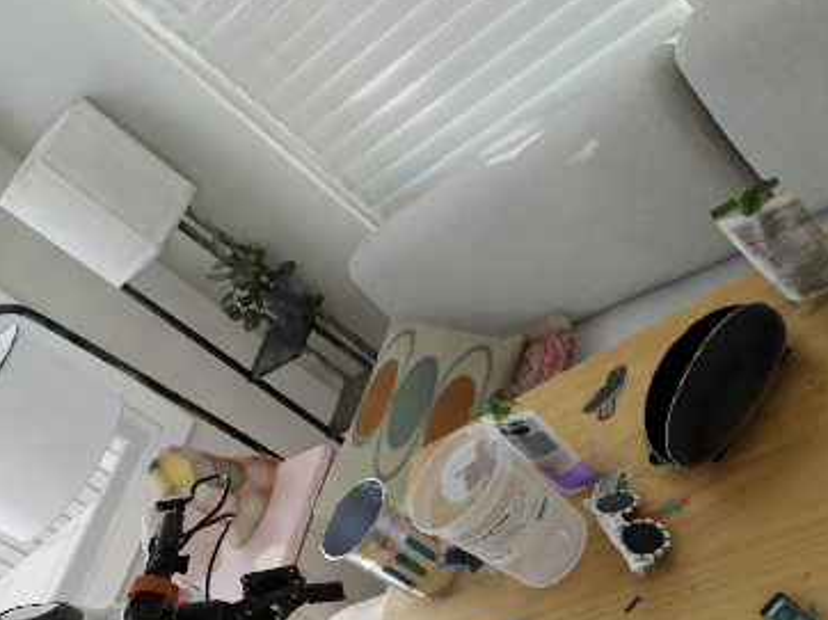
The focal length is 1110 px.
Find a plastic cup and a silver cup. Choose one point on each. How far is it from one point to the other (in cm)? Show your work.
Plastic cup: at (531, 529), depth ≈ 100.5 cm
Silver cup: at (394, 545), depth ≈ 112.9 cm
Offset in the image plane ≈ 13.2 cm
Depth offset = 112.9 - 100.5 = 12.4 cm
Total distance = √(offset in the image plane² + depth offset²) = √(13.2² + 12.4²) = 18.1 cm
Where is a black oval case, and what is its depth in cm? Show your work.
Position in the image: (687, 410)
Edge pixels: (654, 464), (760, 302)
Apparent size = √((760 - 654)² + (464 - 302)²) = 194 px
Actual size ≈ 17.3 cm
Distance from the camera = focal length × actual size / apparent size = 1110 × 17.3 / 194 = 99.0 cm
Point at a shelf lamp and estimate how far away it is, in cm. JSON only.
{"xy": [108, 213], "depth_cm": 242.8}
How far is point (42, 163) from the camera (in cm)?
234.6
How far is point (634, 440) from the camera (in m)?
1.083
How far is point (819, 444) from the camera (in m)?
0.905
